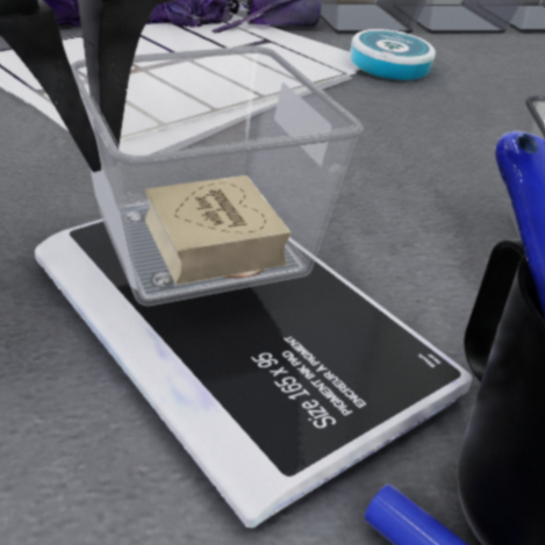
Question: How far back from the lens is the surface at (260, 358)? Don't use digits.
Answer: Twelve inches.

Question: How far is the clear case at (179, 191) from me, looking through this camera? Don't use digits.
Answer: Ten inches.

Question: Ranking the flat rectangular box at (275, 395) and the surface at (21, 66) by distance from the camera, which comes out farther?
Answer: The surface at (21, 66).

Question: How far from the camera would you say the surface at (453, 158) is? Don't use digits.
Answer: Twenty-one inches.

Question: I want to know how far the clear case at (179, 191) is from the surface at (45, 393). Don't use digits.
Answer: Five inches.

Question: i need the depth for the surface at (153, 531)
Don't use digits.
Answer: Ten inches.

